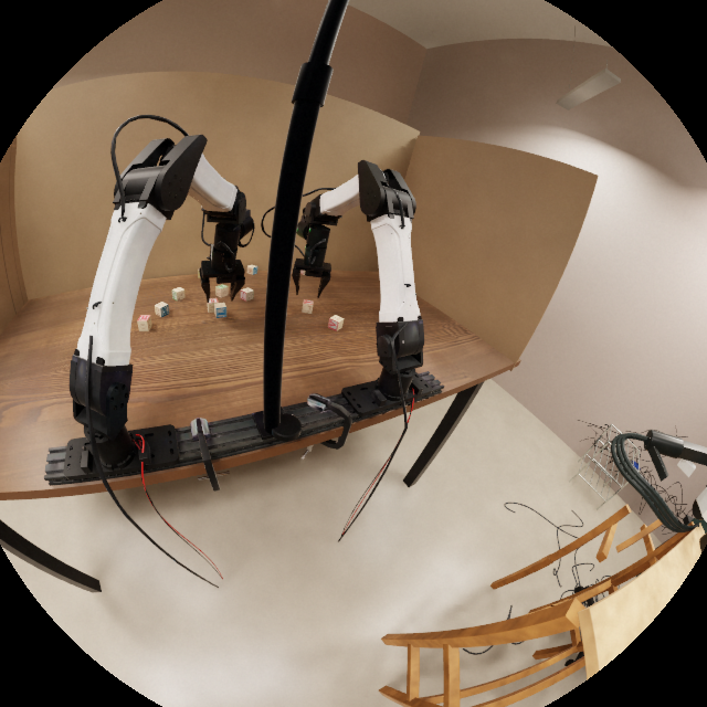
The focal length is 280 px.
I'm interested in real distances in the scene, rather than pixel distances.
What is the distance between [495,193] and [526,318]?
0.473 meters

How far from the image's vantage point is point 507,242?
81.8cm

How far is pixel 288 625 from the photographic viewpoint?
58.8cm

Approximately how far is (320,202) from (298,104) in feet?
1.495

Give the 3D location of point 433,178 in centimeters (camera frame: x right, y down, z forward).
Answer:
(34.5, -75.4, 99.4)

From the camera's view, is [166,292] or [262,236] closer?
[166,292]

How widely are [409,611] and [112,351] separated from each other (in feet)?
3.828

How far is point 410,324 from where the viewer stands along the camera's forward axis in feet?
1.571

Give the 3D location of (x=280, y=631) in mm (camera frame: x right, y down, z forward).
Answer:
(-244, 922, 562)

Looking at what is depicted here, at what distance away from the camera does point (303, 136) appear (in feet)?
0.631

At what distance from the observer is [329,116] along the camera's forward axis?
78.0cm

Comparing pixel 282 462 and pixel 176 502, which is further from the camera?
pixel 282 462

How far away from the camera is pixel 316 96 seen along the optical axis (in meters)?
0.169

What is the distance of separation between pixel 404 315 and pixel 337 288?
60.2 cm

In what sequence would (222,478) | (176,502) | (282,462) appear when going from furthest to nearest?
(282,462), (222,478), (176,502)

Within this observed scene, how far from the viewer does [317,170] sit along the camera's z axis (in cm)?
90.6

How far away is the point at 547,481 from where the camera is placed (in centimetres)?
132.7

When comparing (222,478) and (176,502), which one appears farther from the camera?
(222,478)

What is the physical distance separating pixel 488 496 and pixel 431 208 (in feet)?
4.708

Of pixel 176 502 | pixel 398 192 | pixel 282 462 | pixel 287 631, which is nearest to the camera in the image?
pixel 398 192

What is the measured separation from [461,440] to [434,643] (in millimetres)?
1257

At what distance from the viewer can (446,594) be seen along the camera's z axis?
29.82 inches

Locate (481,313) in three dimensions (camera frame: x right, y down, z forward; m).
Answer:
(0.474, -0.150, 0.947)
